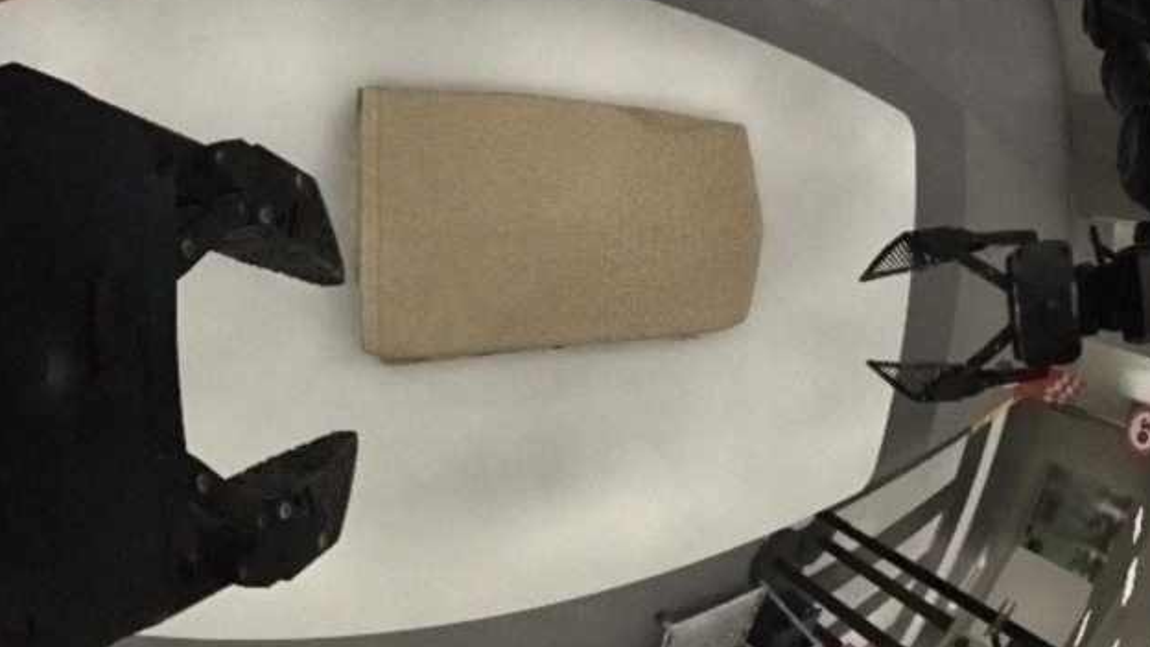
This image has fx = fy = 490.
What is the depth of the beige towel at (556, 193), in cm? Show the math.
Physical size ≈ 19.0 cm
Opposite edges: (556, 97), (556, 347)
Size in the image = 347 - 97 = 250 px
Distance from the camera = focal length * physical size / size in the image = 490 * 19.0 / 250 = 37.2 cm
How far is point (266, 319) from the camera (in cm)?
32.1
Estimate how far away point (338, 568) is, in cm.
37.4
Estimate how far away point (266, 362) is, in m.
0.326
